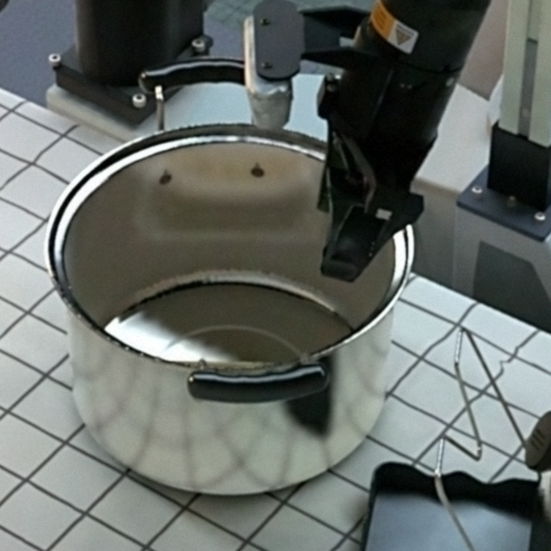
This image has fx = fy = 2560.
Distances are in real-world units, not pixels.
Prompt: I'm wondering how far pixel (348, 457) is from pixel (428, 458).
Response: 5cm.

Prompt: Check whether the distance from the camera to pixel (104, 448) exceeds 300cm. (yes/no)
Response: No.

Prompt: How far is pixel (125, 119) from where the picture was taken?
Response: 184cm.

